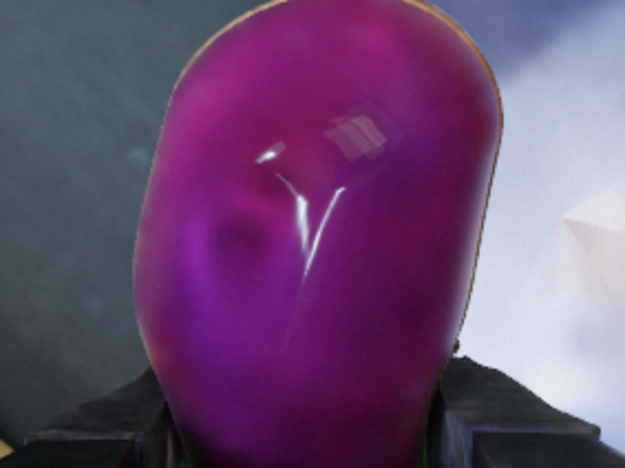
Which object, the purple toy eggplant near (281, 131) or the spot at (131, 5), has more distance to the camera? Reply in plain English. -> The spot at (131, 5) is the more distant one.
Which object, the spot at (297, 292) or the spot at (533, 56), has more distance to the camera? Reply in plain English. -> The spot at (533, 56) is the more distant one.
Which object, the spot at (237, 272) or the spot at (32, 109), has more distance to the camera? Reply in plain English. -> The spot at (32, 109) is the more distant one.
Which object, the spot at (232, 206) or the spot at (619, 354), has more distance to the camera? Reply in plain English. -> The spot at (619, 354) is the more distant one.
how far away is the spot at (619, 354) from the spot at (237, 272)
Measure in centimeters. No need to be exact. Reply in plain English. -> Looks like 13 centimeters.
Taking depth into account, what's the distance between the spot at (131, 5) and the spot at (32, 109) (centimeters)? No need to be exact. Reply in plain English. -> roughly 3 centimeters
